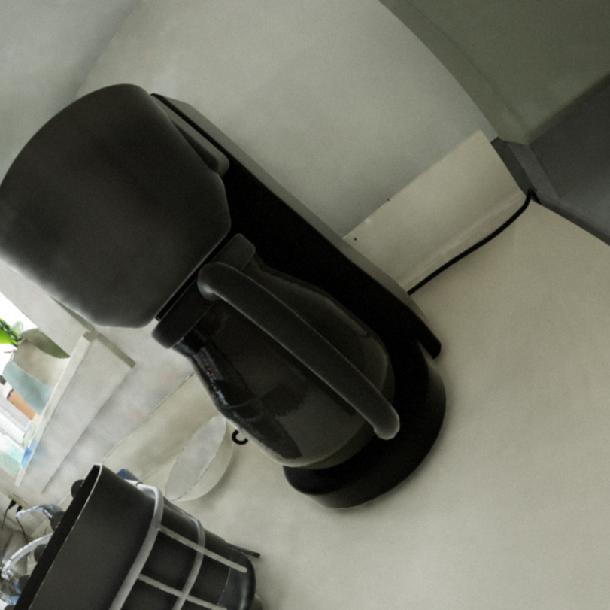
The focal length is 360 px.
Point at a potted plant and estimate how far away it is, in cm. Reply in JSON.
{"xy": [38, 359], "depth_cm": 57.1}
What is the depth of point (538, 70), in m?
0.176
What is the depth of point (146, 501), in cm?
19.6
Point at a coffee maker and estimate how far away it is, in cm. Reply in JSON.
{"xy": [290, 333], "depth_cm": 14.2}
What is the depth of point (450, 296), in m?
0.321
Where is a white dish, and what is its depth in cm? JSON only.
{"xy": [215, 436], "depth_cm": 50.3}
